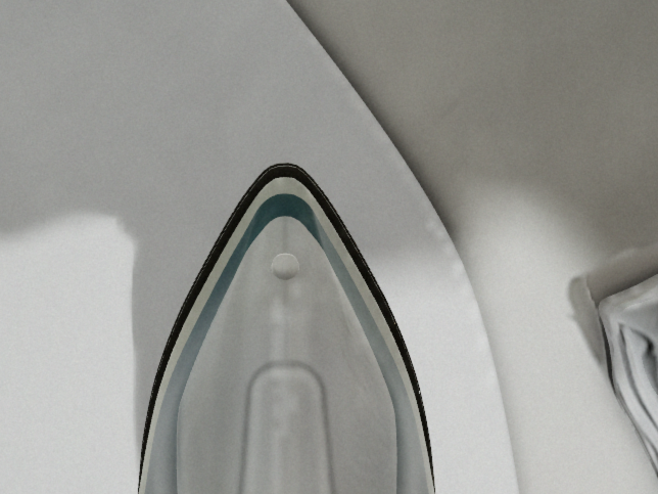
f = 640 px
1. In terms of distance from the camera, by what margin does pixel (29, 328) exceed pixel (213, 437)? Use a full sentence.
Seen from the camera, pixel (29, 328) lies further off than pixel (213, 437) by about 8.4 inches.
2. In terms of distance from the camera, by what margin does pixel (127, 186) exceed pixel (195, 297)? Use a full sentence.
Seen from the camera, pixel (127, 186) lies further off than pixel (195, 297) by about 6.1 inches.
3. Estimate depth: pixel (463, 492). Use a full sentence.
The camera sees pixel (463, 492) at a depth of 13.0 inches.
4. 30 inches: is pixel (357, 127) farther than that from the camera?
no
